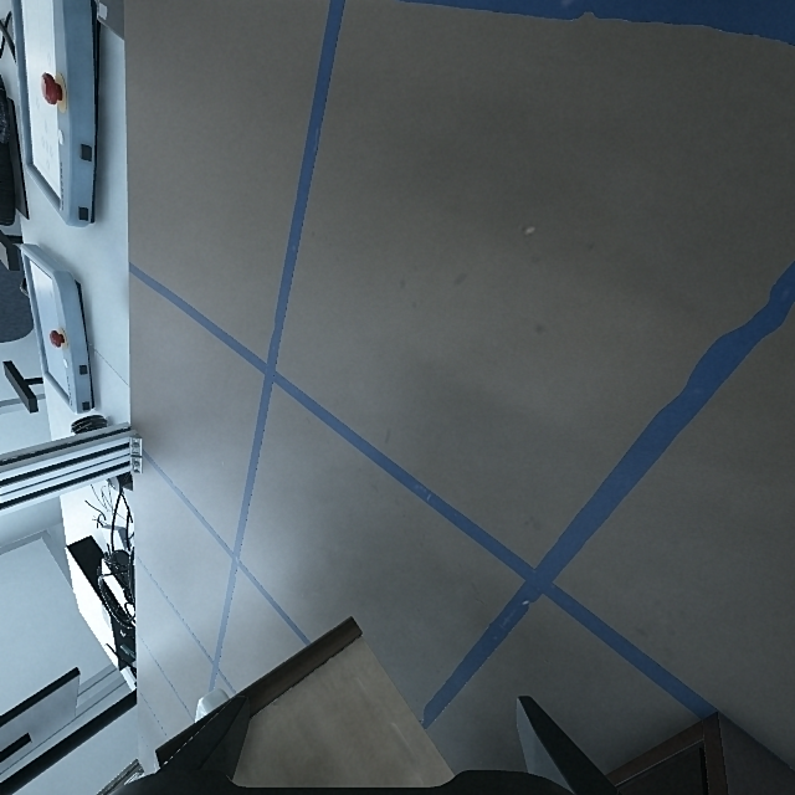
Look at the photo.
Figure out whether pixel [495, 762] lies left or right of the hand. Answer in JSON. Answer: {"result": "right"}
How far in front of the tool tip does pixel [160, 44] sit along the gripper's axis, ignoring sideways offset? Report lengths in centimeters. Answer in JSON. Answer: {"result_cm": 18.8}
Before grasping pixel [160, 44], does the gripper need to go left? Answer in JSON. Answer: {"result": true}
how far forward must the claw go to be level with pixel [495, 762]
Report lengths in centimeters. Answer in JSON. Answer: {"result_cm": 12.8}
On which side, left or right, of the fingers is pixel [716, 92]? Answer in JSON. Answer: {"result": "right"}
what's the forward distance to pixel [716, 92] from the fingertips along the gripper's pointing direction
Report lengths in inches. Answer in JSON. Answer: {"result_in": 0.8}
